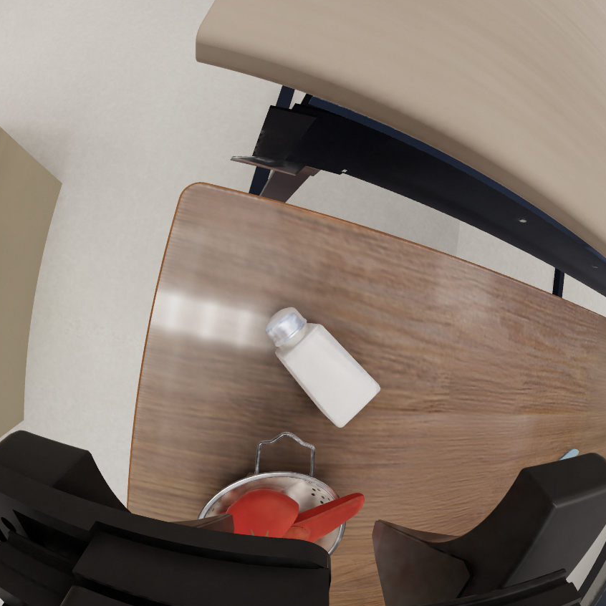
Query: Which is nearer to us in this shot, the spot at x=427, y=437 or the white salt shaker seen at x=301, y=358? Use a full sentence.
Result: Between the spot at x=427, y=437 and the white salt shaker seen at x=301, y=358, the one that comes first in depth is the white salt shaker seen at x=301, y=358.
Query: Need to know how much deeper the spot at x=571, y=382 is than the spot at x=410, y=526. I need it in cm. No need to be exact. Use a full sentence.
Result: The front-to-back separation from the spot at x=410, y=526 back to the spot at x=571, y=382 is 6 cm.
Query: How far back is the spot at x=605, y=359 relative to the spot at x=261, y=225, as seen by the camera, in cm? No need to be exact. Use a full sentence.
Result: The depth of the spot at x=605, y=359 exceeds that of the spot at x=261, y=225 by 12 cm.
